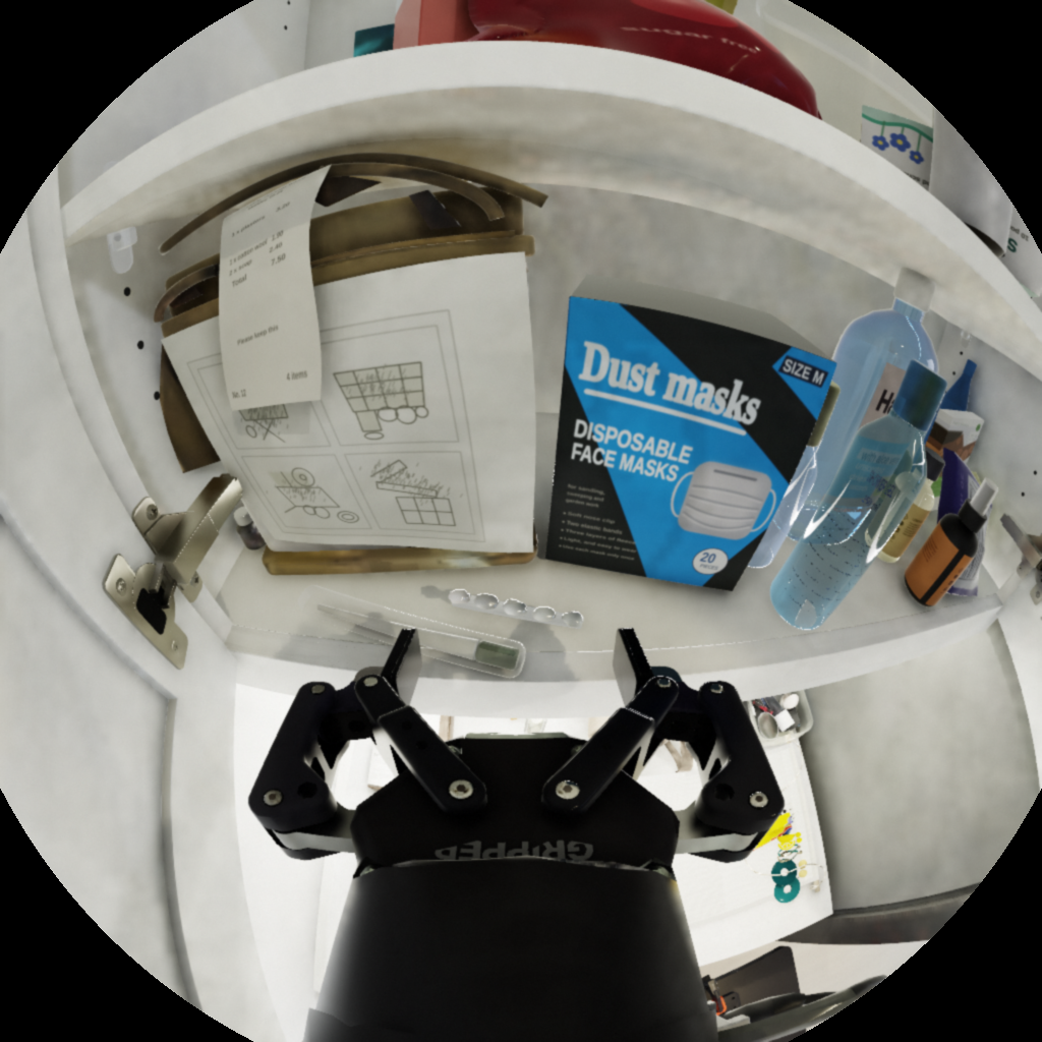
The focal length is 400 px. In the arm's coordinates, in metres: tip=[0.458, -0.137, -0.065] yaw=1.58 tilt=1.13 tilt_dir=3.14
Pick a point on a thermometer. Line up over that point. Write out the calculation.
Thermometer: at (468, 644)
Spot straight below the gripper: (516, 652)
Gap right in the picture ~ -0.025 m
Gap up in the picture ~ 0.004 m
Picture right, in the arm's axes = (cos(yaw), sin(yaw)) = (cos(1.58), sin(1.58)) = (-0.009, 1.000)
Picture up, in the arm's axes = (-sin(yaw), cos(yaw)) = (-1.000, -0.009)
Move = gap right * picture right + gap up * picture up = -0.025 * (-0.009, 1.000) + 0.004 * (-1.000, -0.009) = (-0.004, -0.025) m
Target = tip + move = (0.458, -0.137) + (-0.004, -0.025) = (0.454, -0.162) m
Distance to move = sqrt((-0.004)**2 + (-0.025)**2) = 0.025 m
Already lined up (within 0.02 m)? 0.025 >= 0.02, so no
